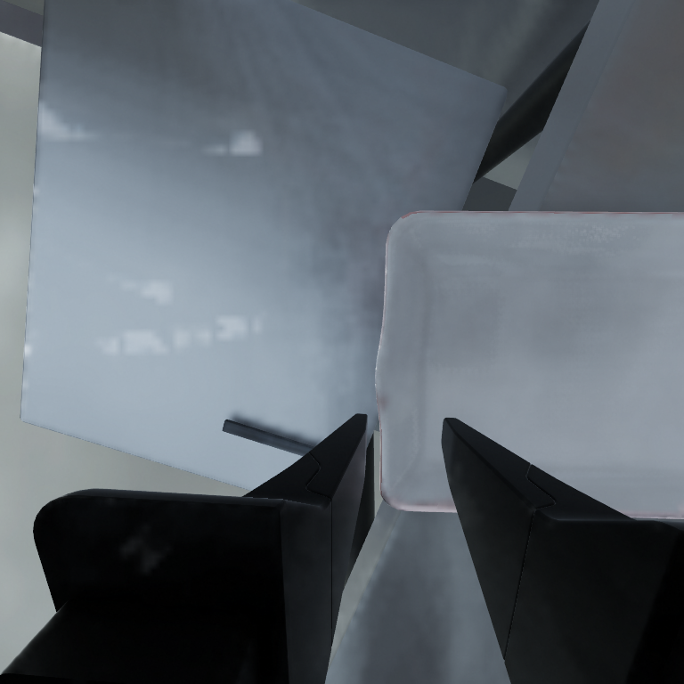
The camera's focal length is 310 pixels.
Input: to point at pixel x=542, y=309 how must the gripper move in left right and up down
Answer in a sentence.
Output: Translate 6.1 centimeters right and 3.7 centimeters up.
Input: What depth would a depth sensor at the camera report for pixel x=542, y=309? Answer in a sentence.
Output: It's about 13.2 centimeters away.
